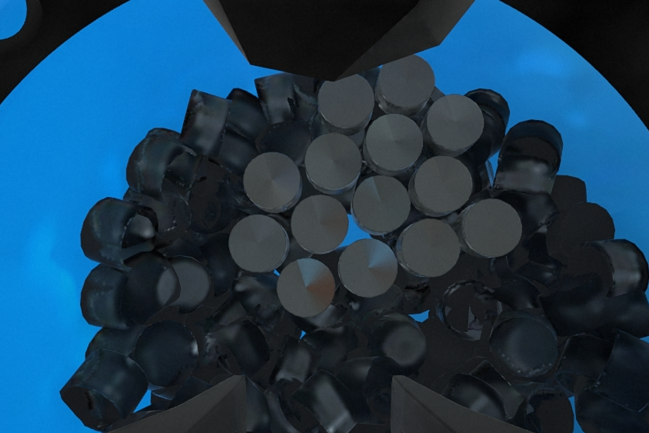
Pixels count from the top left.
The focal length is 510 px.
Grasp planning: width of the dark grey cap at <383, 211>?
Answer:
3.0 centimetres
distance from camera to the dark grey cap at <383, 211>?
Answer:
24.5 centimetres
